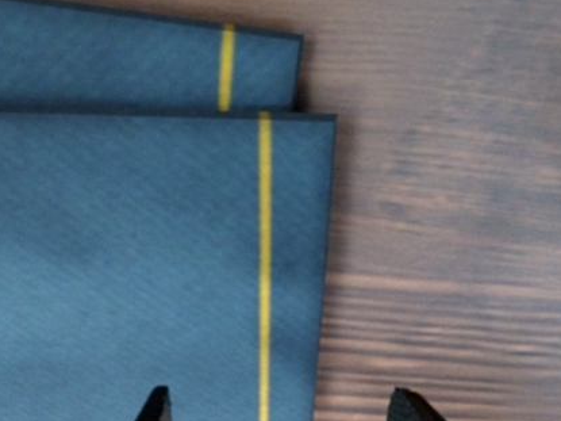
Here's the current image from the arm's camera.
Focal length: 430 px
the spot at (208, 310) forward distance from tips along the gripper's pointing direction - 27 millimetres
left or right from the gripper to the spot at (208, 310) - left
